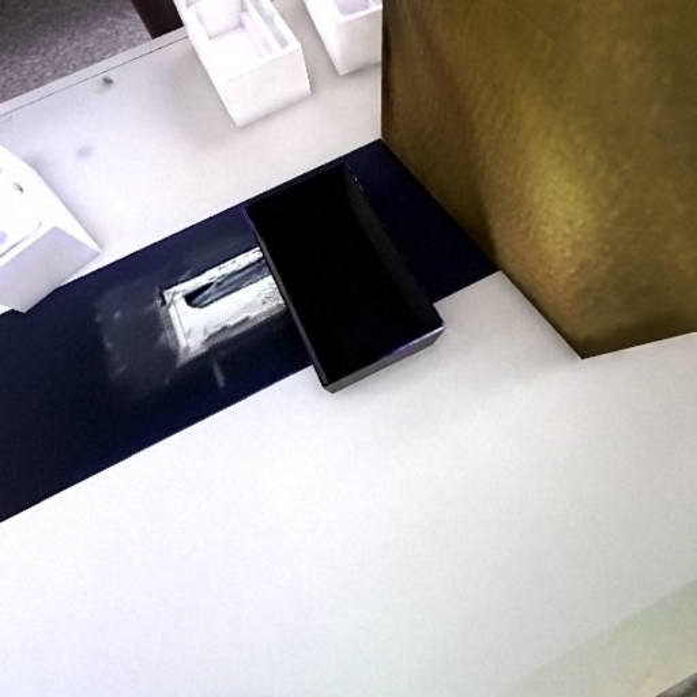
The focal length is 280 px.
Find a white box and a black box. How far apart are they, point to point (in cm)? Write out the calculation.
White box: at (26, 268), depth ≈ 27.2 cm
Black box: at (347, 263), depth ≈ 28.0 cm
Difference in the image plane ≈ 30.7 cm
Depth difference = 28.0 − 27.2 = 0.8 cm
Straight-line distance = √(difference in the image plane² + depth difference²) = √(30.7² + 0.8²) = 30.7 cm
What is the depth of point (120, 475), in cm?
24.7
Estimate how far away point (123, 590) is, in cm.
22.4
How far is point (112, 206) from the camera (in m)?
0.32
